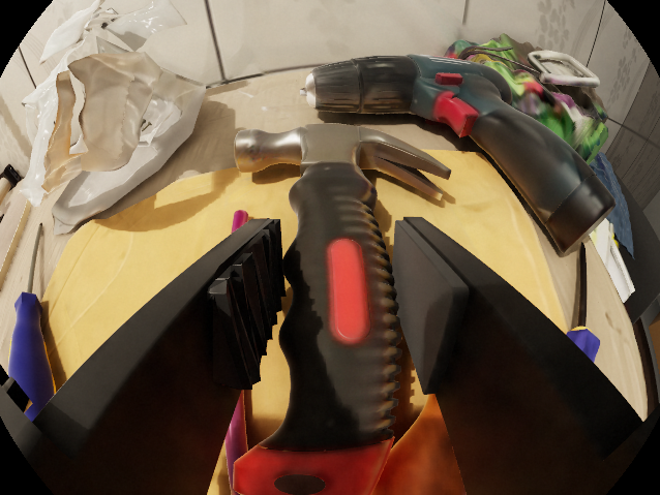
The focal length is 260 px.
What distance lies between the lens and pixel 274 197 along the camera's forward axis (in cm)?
13.3

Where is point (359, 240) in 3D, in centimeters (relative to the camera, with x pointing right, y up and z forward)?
(0.9, 0.2, 8.1)

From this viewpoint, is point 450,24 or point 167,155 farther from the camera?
point 450,24

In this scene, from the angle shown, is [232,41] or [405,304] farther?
[232,41]

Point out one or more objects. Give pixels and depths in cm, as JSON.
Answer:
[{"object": "white plastic bag", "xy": [160, 96], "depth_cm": 20.6}, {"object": "blue grey cordless drill", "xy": [467, 95], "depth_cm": 13.6}, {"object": "green patterned bag", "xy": [588, 146], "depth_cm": 22.4}]

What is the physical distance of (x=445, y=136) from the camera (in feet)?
0.552

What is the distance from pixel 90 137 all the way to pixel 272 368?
0.545ft

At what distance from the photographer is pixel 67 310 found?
0.095 meters

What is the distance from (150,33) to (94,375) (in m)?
0.280

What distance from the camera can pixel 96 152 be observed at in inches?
4.27

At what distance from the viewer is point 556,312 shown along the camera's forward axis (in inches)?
3.52

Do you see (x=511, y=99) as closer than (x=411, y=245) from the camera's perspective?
No

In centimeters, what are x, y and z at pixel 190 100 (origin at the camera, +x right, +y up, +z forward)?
(-12.4, 13.1, 17.8)

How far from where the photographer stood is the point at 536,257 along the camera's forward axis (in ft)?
0.350

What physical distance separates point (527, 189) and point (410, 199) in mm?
74

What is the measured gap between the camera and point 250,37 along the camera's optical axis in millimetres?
222

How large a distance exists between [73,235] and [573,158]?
0.336 metres

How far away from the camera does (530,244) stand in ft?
0.366
